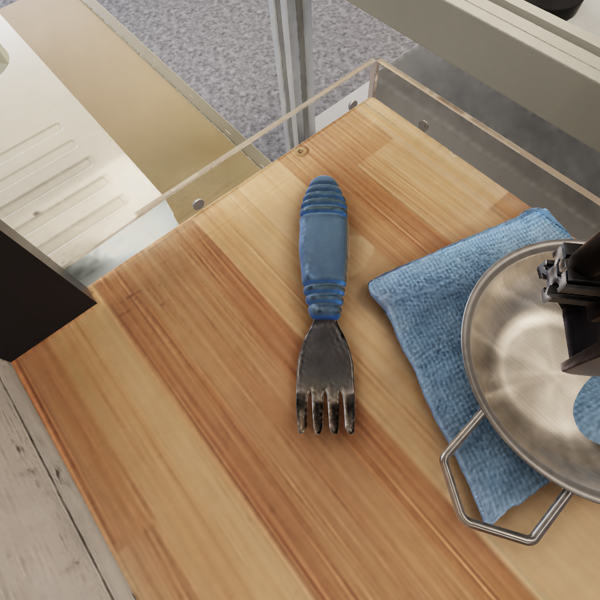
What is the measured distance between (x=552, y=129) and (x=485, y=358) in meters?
0.432

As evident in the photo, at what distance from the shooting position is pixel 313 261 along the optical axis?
18.5cm

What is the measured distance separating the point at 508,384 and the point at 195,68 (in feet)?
3.900

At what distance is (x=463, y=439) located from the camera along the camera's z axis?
130 mm

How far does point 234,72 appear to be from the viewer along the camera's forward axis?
1.058 m

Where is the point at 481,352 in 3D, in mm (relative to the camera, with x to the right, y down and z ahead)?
(78, 22, 167)

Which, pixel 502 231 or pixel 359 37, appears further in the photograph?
pixel 359 37

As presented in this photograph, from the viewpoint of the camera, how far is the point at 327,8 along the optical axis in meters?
1.149

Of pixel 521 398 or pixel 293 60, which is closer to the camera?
pixel 521 398

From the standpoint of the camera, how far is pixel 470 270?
18.5cm

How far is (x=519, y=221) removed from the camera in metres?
0.197

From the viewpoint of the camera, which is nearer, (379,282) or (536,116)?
(379,282)

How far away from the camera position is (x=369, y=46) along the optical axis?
1.069 meters

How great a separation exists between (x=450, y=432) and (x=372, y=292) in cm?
6.8

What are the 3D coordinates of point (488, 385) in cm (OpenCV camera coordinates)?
(7.8, 3.6, 16.2)

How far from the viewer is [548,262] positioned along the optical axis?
3.43 inches

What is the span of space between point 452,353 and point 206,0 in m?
1.437

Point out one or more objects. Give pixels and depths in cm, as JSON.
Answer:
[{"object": "beige panel", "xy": [150, 58], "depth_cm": 39.8}, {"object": "silver wok", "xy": [528, 371], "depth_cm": 16.6}, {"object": "fork", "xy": [328, 282], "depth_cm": 18.2}]
